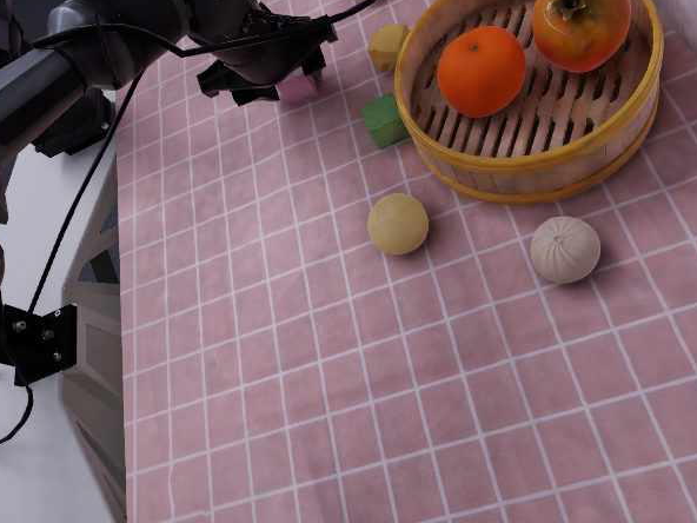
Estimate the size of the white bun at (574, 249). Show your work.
Real size ≈ 5.0 cm
Endpoints: (531, 249), (600, 249)
Size in the image = 600 - 531 = 69 px
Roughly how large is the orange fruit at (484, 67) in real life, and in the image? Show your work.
Real size ≈ 7.5 cm
Endpoints: (449, 103), (515, 37)
Size in the image = sqrt((515 - 449)^2 + (103 - 37)^2) = 93 px
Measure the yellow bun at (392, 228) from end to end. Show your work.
Real size ≈ 5.3 cm
Endpoints: (376, 246), (419, 202)
Size in the image = sqrt((419 - 376)^2 + (246 - 202)^2) = 62 px
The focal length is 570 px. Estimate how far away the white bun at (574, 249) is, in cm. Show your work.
Distance from the camera = focal length * real size / size in the image = 570 * 5.0 / 69 = 41.3 cm
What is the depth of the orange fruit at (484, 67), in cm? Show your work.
Distance from the camera = focal length * real size / size in the image = 570 * 7.5 / 93 = 46.0 cm
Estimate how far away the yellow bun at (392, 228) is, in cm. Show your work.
Distance from the camera = focal length * real size / size in the image = 570 * 5.3 / 62 = 48.7 cm
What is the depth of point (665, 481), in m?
0.375
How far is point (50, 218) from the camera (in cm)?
72.2
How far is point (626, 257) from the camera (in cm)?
44.2
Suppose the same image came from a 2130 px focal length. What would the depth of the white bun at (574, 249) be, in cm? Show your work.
Distance from the camera = focal length * real size / size in the image = 2130 * 5.0 / 69 = 154.3 cm
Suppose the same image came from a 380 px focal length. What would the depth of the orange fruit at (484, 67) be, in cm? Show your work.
Distance from the camera = focal length * real size / size in the image = 380 * 7.5 / 93 = 30.6 cm
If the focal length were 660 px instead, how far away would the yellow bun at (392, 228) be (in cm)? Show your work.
Distance from the camera = focal length * real size / size in the image = 660 * 5.3 / 62 = 56.4 cm
